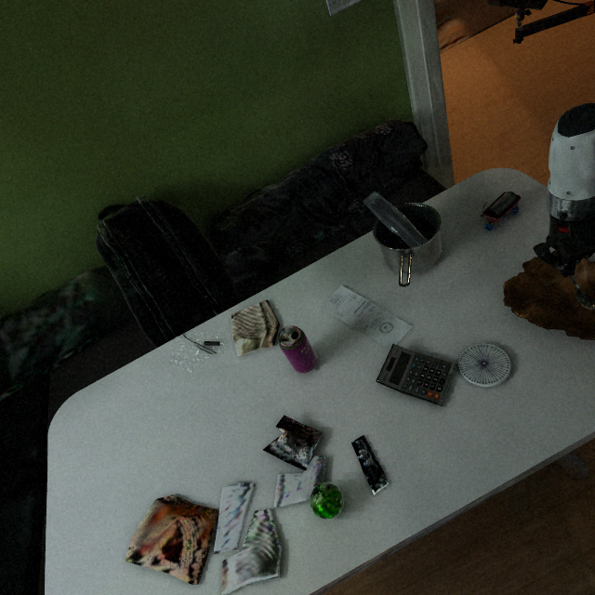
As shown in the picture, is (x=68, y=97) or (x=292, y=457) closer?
(x=292, y=457)

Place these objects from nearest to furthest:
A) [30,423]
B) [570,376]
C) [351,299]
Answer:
[570,376]
[351,299]
[30,423]

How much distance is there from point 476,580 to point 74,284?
161.4 cm

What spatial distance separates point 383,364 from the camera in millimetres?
1033

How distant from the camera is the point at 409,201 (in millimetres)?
1712

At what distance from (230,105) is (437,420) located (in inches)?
47.94

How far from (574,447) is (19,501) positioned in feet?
5.04

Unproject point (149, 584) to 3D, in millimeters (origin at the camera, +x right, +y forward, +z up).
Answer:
(-297, 926, -575)

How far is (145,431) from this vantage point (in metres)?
1.17

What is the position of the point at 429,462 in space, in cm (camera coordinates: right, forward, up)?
(25.8, 89.8, -32.1)

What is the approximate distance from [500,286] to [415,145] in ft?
2.42

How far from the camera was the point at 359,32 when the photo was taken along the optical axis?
1564 mm

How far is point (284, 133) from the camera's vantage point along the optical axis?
1699mm

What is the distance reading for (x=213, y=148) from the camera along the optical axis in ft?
5.40

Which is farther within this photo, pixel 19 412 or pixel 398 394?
pixel 19 412

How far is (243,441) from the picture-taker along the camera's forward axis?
3.482 ft

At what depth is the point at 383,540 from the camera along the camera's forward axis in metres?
0.84

